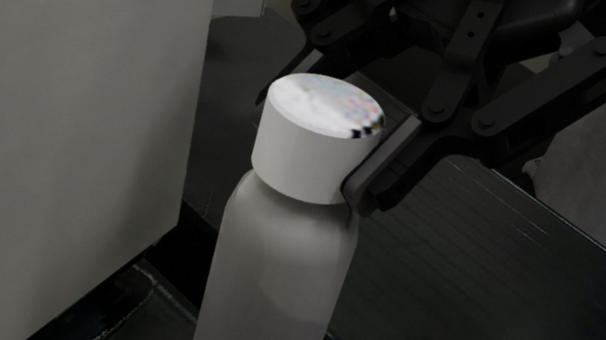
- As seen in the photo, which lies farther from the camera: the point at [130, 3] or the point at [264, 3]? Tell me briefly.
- Looks like the point at [264, 3].
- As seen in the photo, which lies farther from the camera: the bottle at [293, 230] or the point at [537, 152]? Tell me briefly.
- Looks like the point at [537, 152].
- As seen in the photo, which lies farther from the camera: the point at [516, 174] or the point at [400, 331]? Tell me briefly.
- Looks like the point at [516, 174].
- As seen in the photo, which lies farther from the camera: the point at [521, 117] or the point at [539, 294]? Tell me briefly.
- Looks like the point at [539, 294].
